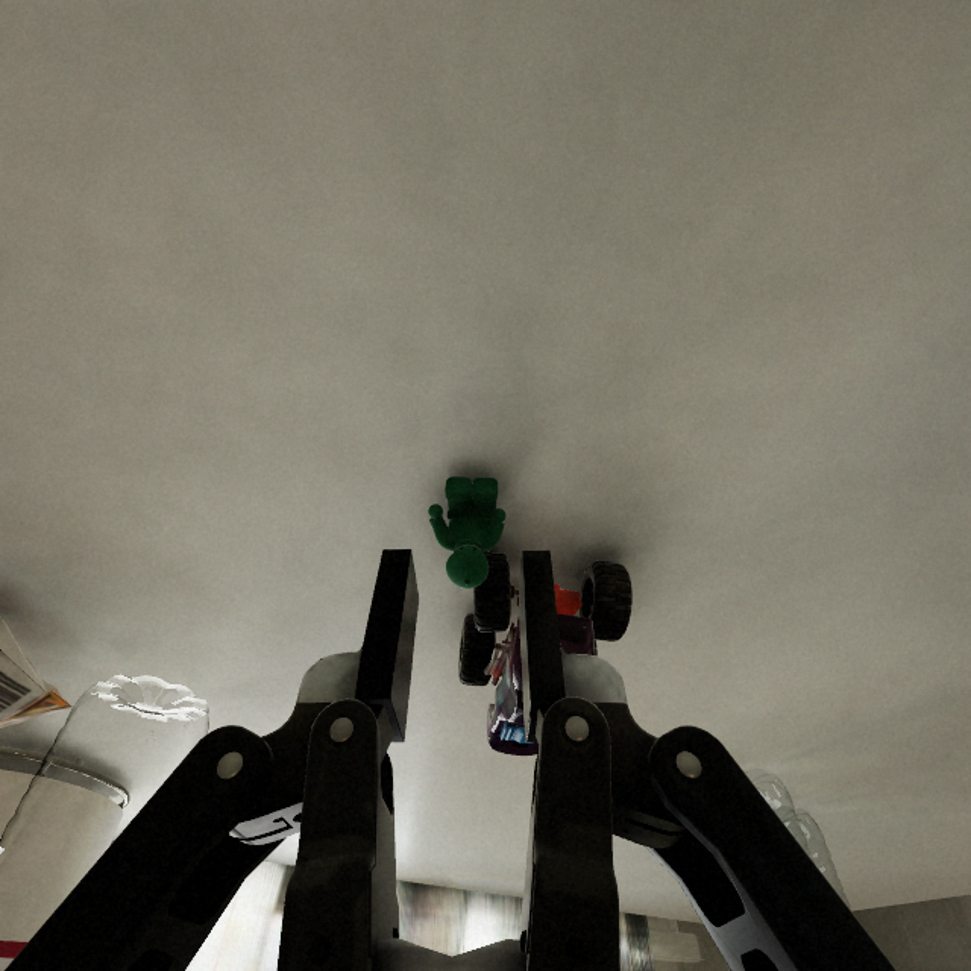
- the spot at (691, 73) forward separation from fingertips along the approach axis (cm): 4
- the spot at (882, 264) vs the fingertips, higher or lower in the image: higher
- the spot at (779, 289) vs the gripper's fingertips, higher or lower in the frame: higher
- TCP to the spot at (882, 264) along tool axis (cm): 4
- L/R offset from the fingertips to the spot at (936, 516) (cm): 16 to the right
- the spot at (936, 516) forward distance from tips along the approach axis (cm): 4
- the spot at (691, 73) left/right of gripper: right
